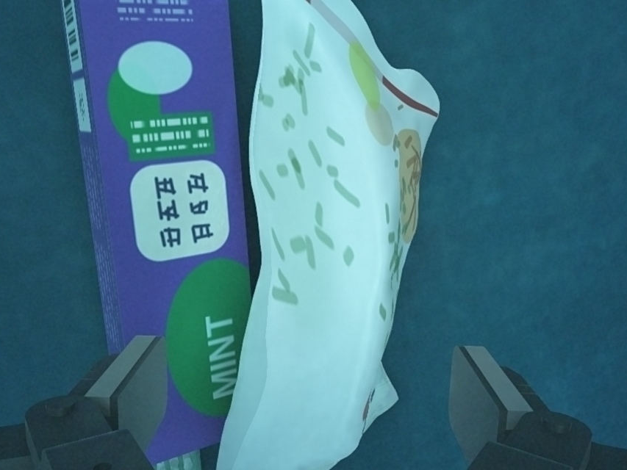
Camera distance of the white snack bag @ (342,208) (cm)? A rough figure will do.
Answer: 19 cm
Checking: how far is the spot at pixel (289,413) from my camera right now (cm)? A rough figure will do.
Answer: 19 cm
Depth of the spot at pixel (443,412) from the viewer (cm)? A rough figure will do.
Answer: 32 cm
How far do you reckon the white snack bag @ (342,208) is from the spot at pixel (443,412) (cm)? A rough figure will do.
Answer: 18 cm
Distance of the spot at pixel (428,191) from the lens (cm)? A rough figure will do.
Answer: 29 cm
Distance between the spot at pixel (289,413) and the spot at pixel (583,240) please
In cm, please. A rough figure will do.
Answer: 22 cm
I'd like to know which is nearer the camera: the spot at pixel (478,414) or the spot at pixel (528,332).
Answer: The spot at pixel (478,414)
